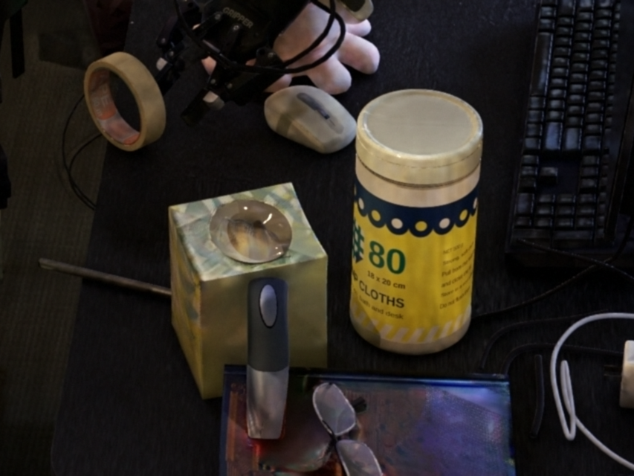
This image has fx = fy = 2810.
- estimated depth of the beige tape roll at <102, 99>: 9ft
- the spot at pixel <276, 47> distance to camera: 9ft
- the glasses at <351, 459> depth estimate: 7ft
